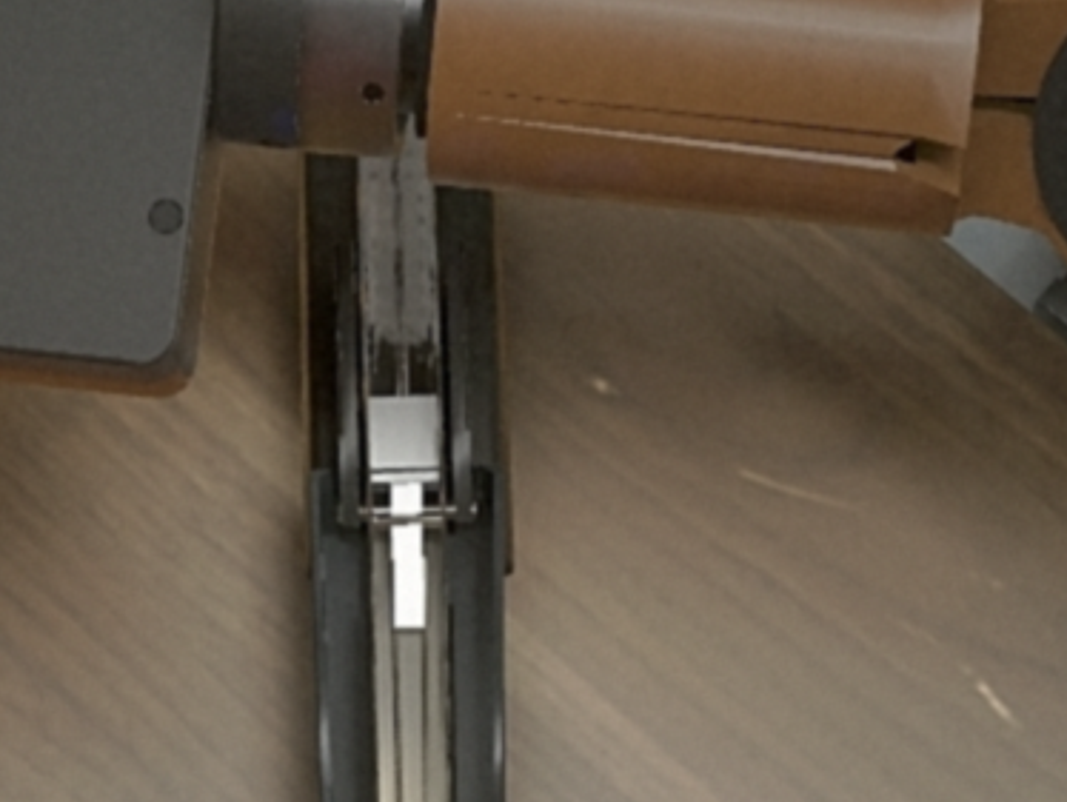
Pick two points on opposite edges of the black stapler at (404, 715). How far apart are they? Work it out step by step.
Actual size ≈ 3.3 cm
Opposite edges: (317, 719), (504, 711)
Apparent size = √((504 − 317)² + (719 − 711)²) = 187 px
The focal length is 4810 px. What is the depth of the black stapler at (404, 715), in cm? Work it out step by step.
Distance from the camera = focal length × actual size ÷ apparent size = 4810 × 3.3 ÷ 187 = 84.9 cm
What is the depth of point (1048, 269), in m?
1.470
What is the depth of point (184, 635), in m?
0.880
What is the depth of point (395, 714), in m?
0.847
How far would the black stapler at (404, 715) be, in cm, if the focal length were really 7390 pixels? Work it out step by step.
Distance from the camera = focal length × actual size ÷ apparent size = 7390 × 3.3 ÷ 187 = 130.4 cm
